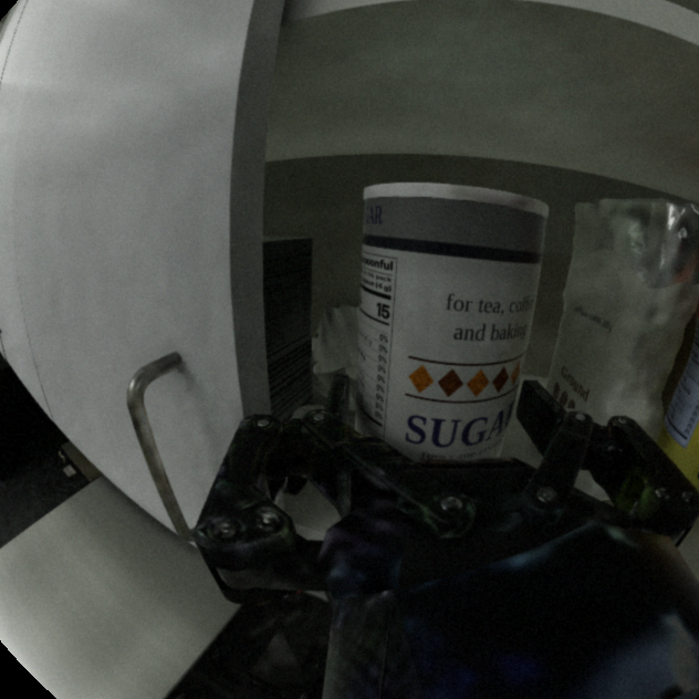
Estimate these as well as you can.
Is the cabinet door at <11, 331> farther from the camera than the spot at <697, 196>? Yes
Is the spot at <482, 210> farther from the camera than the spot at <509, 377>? No
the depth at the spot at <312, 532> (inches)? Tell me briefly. 7.0 in, roughly.
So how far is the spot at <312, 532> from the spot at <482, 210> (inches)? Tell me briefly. It's about 7.3 in.
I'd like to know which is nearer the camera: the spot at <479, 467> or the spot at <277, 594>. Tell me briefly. Closer: the spot at <277, 594>
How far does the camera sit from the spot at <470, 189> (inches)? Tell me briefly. Its depth is about 3.5 in.
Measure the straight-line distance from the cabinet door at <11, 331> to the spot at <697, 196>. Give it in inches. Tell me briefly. They're about 37.9 in apart.
